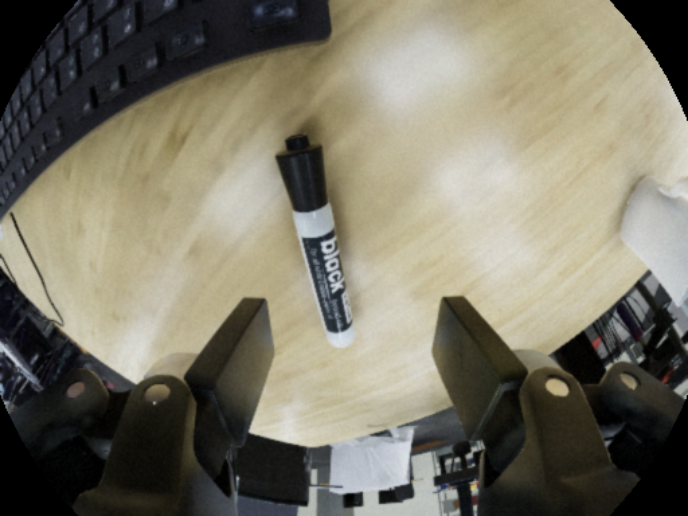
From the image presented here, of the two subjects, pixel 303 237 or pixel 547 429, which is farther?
pixel 303 237

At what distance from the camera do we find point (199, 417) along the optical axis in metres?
0.03

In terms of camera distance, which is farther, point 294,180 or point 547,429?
point 294,180

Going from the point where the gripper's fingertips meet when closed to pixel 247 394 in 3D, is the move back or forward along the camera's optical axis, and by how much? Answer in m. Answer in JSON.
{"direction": "back", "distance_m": 0.027}

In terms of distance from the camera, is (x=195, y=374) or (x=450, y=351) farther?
(x=450, y=351)

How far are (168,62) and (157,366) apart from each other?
0.300 ft

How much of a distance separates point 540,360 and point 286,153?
0.10 metres

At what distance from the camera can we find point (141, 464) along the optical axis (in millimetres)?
16

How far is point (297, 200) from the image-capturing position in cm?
9.4

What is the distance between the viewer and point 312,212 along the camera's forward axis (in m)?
0.10

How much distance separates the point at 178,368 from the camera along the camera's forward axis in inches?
1.61

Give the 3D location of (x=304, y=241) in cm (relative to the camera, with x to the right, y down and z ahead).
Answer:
(-1.7, -0.7, 10.6)

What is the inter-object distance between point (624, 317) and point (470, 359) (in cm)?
55.3

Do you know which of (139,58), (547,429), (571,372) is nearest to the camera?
(547,429)

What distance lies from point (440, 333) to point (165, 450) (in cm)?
7.0

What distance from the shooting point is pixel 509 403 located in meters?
0.03

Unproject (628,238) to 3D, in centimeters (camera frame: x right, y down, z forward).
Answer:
(23.0, -1.6, 11.2)

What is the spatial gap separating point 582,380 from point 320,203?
511 mm

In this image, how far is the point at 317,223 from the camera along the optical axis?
10.0 centimetres

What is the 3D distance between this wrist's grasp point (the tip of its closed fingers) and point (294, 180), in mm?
54

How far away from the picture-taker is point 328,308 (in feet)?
0.42

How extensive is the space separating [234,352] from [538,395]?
0.182 feet

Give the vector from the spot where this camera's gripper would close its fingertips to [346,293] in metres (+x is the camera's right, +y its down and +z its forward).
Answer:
(-0.002, -0.002, 0.053)

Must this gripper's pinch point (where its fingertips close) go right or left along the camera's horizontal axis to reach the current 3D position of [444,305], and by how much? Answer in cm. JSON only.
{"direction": "right", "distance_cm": 2.5}

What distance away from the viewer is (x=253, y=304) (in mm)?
65

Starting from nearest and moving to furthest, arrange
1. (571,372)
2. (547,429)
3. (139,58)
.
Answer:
(547,429), (139,58), (571,372)

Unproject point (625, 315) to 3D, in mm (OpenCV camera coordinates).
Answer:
(531, 108, 258)
